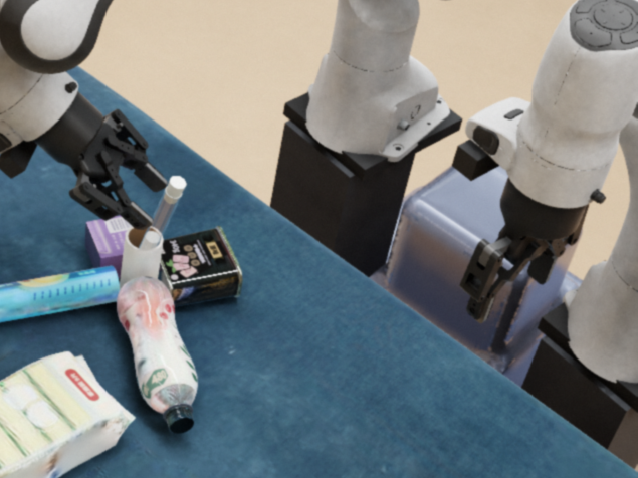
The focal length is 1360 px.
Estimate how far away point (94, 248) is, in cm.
170.3
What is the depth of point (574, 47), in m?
1.10
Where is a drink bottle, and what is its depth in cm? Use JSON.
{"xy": [163, 340], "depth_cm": 157.3}
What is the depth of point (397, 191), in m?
2.04
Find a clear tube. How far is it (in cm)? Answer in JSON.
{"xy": [161, 214], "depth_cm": 158.7}
